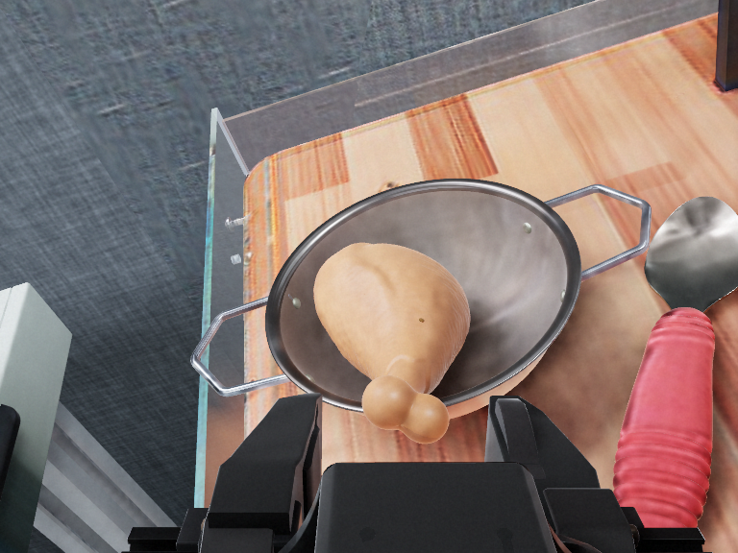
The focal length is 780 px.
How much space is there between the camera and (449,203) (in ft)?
0.901

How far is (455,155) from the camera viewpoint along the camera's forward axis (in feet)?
1.101

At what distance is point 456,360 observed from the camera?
10.02 inches

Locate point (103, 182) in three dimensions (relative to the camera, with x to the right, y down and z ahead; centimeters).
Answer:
(-15.5, -5.5, 45.4)

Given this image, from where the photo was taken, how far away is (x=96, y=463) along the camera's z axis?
1.457 feet

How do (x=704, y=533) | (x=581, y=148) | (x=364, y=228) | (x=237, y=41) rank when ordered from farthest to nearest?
(x=237, y=41) → (x=581, y=148) → (x=364, y=228) → (x=704, y=533)

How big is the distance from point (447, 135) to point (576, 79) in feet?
0.208

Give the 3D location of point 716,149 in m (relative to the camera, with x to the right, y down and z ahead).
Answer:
(0.130, -0.048, 0.291)

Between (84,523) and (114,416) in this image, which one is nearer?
(84,523)

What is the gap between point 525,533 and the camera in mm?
90

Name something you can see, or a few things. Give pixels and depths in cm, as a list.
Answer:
- chicken drumstick (404, 327): 21.6 cm
- spoon (677, 482): 19.2 cm

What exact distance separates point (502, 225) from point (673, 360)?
0.077m

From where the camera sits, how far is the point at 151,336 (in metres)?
0.542

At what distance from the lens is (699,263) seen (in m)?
0.253

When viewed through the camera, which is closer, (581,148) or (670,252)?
(670,252)

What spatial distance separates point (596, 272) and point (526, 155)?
0.352ft

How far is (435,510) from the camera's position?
3.69 inches

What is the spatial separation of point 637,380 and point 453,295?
57 millimetres
